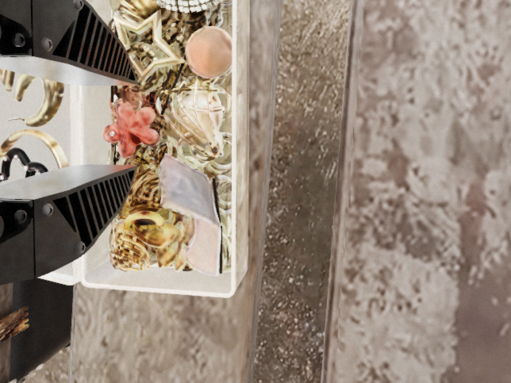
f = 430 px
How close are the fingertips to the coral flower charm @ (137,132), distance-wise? Approximately 1.3cm
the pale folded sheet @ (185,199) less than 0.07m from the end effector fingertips Yes
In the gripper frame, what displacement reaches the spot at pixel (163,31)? 1.3cm to the right, 4.4cm up, 2.6cm forward
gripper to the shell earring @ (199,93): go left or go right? Right
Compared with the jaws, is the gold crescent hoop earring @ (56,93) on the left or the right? Left
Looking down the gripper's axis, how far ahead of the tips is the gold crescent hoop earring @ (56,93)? Approximately 0.6cm
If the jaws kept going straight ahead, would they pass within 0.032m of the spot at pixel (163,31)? No
